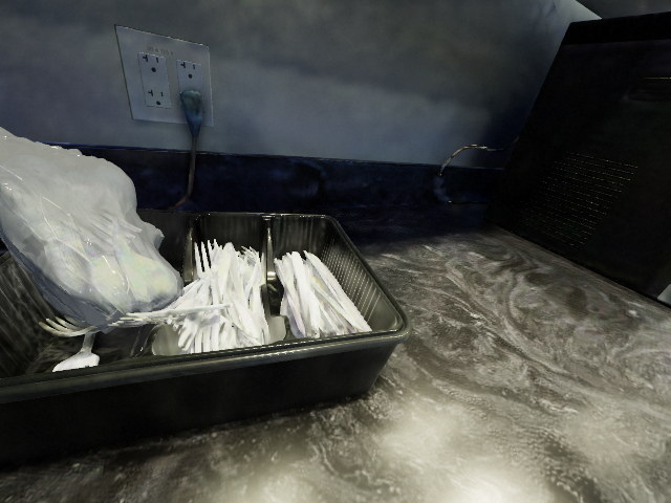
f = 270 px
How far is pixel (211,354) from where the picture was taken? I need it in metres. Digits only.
0.162
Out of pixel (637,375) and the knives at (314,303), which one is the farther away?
pixel (637,375)
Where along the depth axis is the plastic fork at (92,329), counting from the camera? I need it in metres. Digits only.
0.220
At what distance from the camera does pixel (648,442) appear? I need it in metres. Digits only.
0.243
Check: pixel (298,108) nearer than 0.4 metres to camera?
no
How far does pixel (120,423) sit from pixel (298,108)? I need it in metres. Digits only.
0.508
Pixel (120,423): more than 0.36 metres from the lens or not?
no
